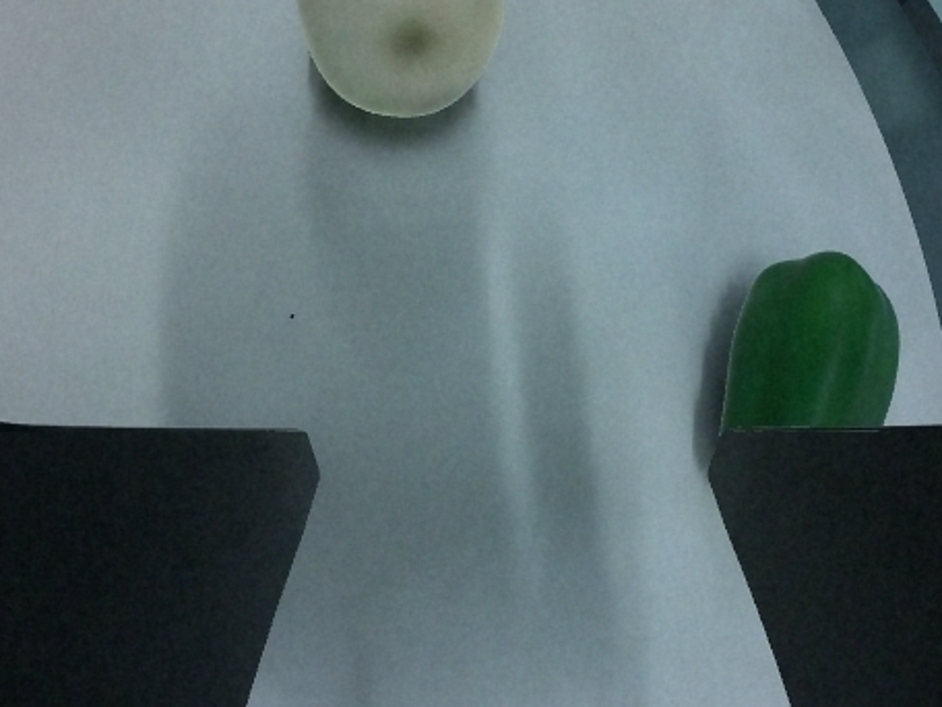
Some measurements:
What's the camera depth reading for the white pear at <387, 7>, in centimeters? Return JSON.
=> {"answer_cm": 10.5}
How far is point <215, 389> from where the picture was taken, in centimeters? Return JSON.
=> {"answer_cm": 14.0}
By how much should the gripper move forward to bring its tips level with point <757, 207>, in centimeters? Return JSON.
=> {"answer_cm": 16.6}
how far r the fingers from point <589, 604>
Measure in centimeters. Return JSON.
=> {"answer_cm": 10.1}
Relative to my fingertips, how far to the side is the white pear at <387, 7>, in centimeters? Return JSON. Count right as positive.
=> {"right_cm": -3.1}
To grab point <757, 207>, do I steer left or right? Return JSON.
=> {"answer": "right"}
